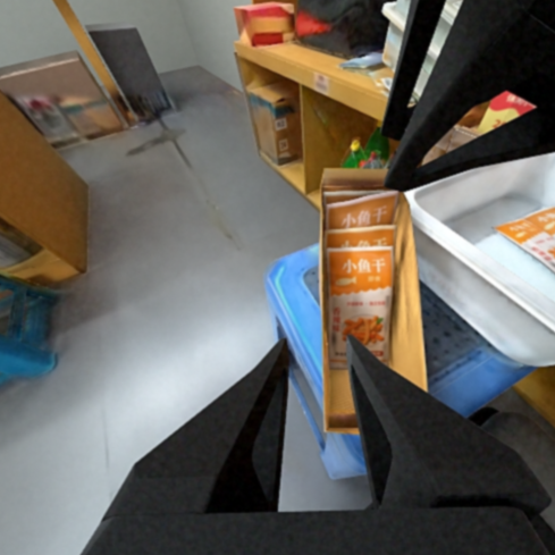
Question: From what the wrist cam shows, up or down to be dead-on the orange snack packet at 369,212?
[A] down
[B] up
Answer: [B] up

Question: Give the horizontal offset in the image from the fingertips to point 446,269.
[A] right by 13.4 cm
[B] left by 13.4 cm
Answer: [A] right by 13.4 cm

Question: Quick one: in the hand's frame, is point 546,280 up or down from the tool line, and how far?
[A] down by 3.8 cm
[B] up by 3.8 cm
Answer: [A] down by 3.8 cm

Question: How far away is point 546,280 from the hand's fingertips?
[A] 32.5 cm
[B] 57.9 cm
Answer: [A] 32.5 cm

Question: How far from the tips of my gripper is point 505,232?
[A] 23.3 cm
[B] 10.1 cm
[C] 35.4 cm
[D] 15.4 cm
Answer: [C] 35.4 cm

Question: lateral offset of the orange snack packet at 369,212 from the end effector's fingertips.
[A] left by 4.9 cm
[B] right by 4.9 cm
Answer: [B] right by 4.9 cm

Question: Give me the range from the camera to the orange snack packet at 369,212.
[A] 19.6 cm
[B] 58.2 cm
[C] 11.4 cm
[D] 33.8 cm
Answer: [A] 19.6 cm

